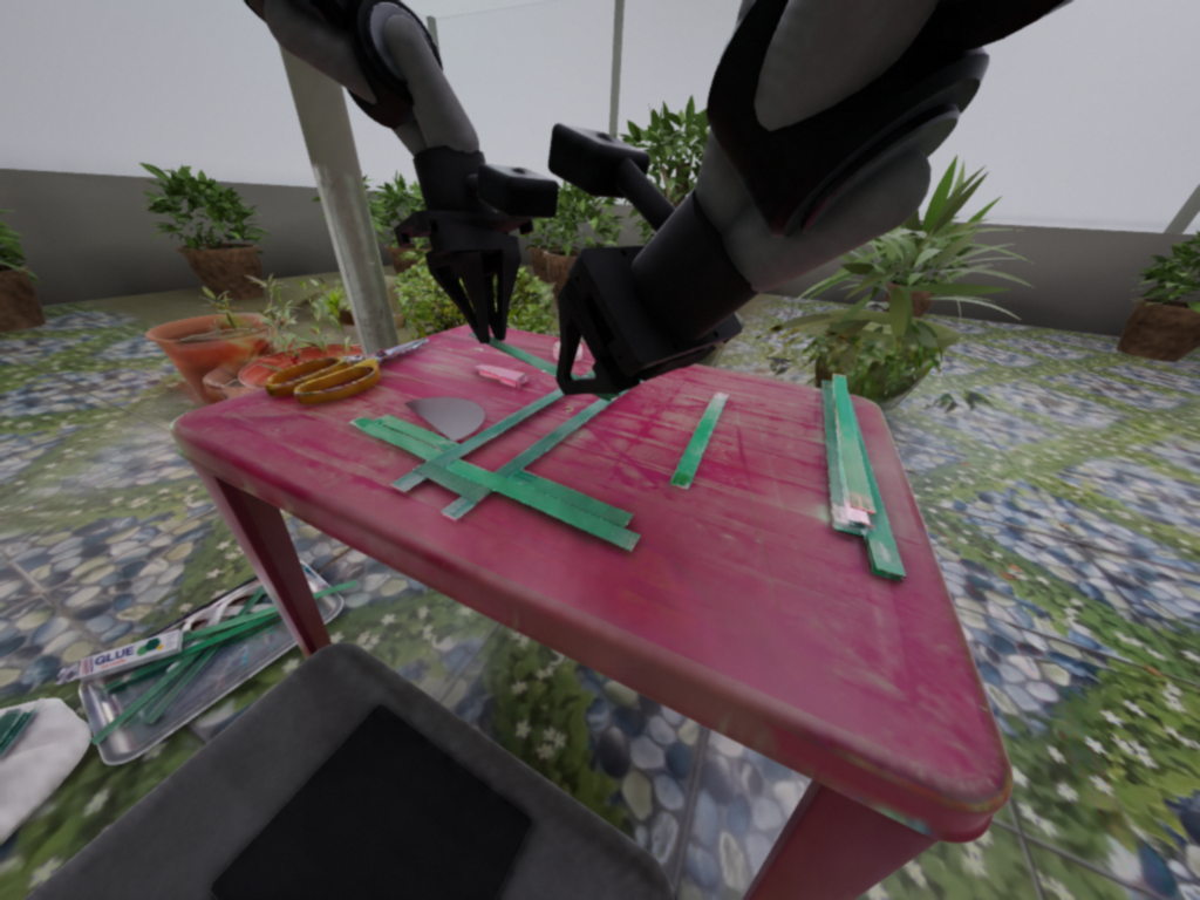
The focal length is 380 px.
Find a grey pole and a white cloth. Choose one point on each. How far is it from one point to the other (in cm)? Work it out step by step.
Grey pole: at (377, 327), depth ~ 90.8 cm
White cloth: at (45, 762), depth ~ 48.3 cm
Offset in the image plane ~ 71.2 cm
Depth offset = 90.8 - 48.3 = 42.5 cm
Total distance = sqrt(offset in the image plane**2 + depth offset**2) = sqrt(71.2**2 + 42.5**2) = 82.9 cm
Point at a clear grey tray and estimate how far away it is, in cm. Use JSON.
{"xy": [266, 641], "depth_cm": 65.8}
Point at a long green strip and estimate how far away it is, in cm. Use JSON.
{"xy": [850, 459], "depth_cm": 31.8}
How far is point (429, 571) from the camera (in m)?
0.23
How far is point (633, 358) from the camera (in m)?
0.18
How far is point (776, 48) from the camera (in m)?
0.10
